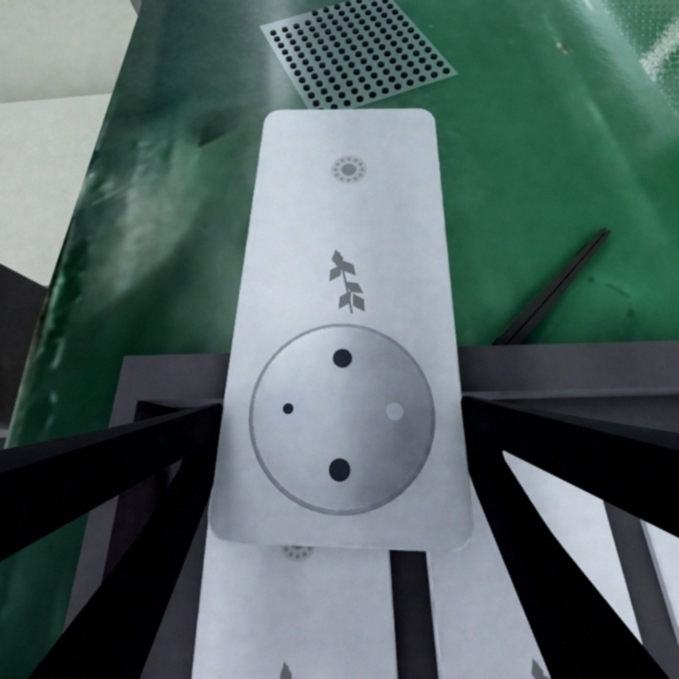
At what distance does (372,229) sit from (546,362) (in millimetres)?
84

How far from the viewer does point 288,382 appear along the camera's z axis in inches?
3.53

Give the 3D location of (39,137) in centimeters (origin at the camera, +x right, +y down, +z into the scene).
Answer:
(-126.4, -85.1, 125.5)

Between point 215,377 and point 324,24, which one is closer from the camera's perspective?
point 215,377

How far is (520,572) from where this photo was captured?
0.199 ft

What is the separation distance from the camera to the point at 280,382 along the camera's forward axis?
90 mm

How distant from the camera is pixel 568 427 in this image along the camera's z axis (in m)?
0.05

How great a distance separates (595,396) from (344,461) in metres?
0.12

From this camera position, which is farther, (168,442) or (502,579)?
(502,579)

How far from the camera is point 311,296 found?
0.10 meters

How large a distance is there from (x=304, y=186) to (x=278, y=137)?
28mm

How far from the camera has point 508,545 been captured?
6.4 centimetres

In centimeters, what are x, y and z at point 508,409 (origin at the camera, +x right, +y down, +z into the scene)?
(3.6, 1.5, 6.4)

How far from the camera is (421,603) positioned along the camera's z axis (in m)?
0.11

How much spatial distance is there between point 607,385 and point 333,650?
138 millimetres

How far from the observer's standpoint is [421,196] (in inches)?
4.37

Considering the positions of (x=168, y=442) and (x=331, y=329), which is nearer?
(x=168, y=442)
